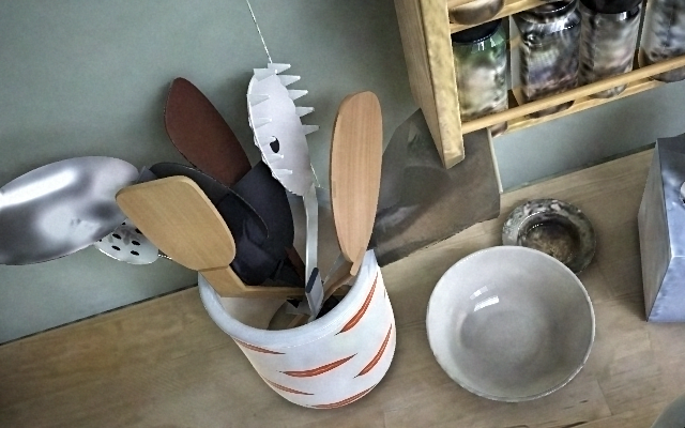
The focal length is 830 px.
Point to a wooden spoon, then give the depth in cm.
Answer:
(347, 192), 56.8 cm

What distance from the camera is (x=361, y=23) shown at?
603 millimetres

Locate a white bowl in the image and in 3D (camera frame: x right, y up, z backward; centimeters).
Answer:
[505,323], at (15.0, -10.1, -76.2)

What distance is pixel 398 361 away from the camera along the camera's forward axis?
0.768m

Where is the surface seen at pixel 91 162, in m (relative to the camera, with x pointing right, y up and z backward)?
(-0.176, 0.036, -0.581)

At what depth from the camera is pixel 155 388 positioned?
799 millimetres

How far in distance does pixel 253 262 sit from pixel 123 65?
0.588 feet

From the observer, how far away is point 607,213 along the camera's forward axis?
80.6 centimetres

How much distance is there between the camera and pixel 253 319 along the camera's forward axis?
29.64 inches

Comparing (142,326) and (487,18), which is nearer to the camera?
(487,18)

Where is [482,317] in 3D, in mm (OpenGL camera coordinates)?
(129, -96, -766)

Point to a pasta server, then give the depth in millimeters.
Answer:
(283, 139), 622 millimeters

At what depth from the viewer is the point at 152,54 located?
58.0cm

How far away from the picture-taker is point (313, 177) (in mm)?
748

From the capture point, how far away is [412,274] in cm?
81.1

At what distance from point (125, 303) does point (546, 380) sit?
428mm

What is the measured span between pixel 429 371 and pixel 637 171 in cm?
29.1

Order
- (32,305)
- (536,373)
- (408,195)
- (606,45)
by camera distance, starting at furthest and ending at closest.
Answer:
(32,305)
(536,373)
(408,195)
(606,45)

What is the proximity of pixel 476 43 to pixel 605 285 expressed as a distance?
33.3 centimetres

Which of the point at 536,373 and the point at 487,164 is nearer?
the point at 487,164
